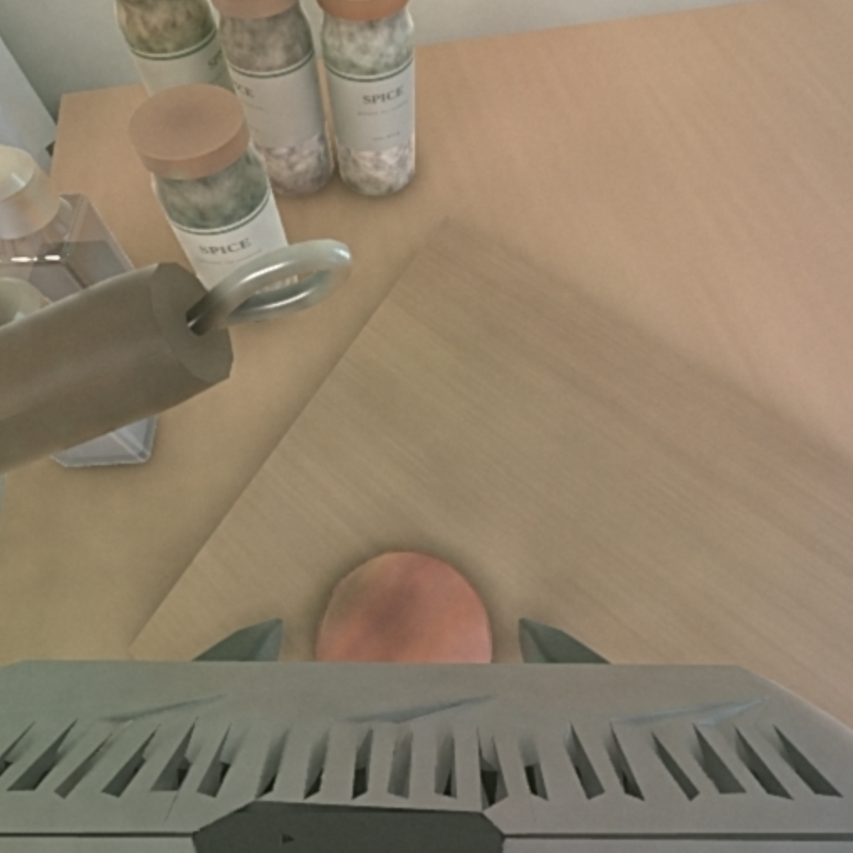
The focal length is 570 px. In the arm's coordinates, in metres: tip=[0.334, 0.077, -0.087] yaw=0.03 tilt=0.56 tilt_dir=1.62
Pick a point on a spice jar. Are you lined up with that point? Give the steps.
Spice jar: pixel (269, 41)
Spot straight below the gripper: (400, 633)
Offset right in the image ≈ -0.062 m
Offset up in the image ≈ 0.253 m
Image right, in the arm's axes = (cos(yaw), sin(yaw)) = (cos(0.03), sin(0.03)) = (1.000, 0.030)
Image up, in the arm's axes = (-sin(yaw), cos(yaw)) = (-0.030, 1.000)
Move = offset right × image right + offset up × image up = -0.062 × (1.000, 0.030) + 0.253 × (-0.030, 1.000) = (-0.070, 0.251) m
New position = tip + move = (0.334, 0.077) + (-0.070, 0.251) = (0.264, 0.328) m
Distance to move = √((-0.070)² + 0.251²) = 0.261 m
Lined up (within 0.02 m)? 0.261 ≥ 0.02, so no
